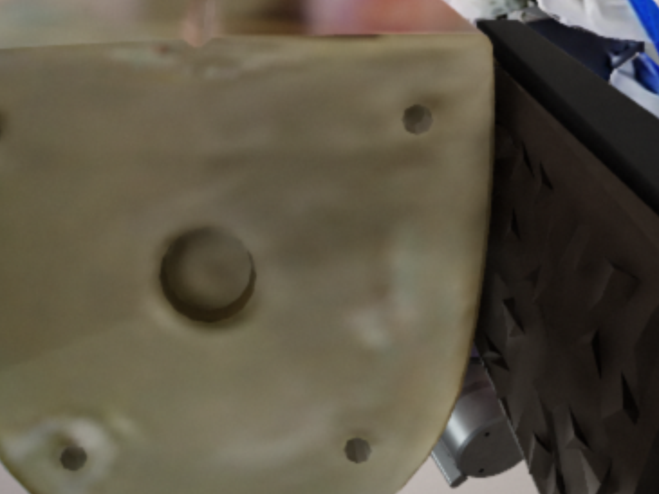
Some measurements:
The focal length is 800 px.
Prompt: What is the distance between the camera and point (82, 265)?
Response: about 2.6 inches

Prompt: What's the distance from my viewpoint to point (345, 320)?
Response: about 2.8 inches

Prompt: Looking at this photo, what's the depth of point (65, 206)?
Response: about 2.6 inches

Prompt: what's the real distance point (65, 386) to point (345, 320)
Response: about 1.0 inches

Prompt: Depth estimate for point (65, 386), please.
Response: about 2.7 inches

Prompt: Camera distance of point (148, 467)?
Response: about 2.9 inches

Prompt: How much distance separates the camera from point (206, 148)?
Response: about 2.6 inches

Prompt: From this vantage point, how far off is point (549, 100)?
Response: about 2.5 inches

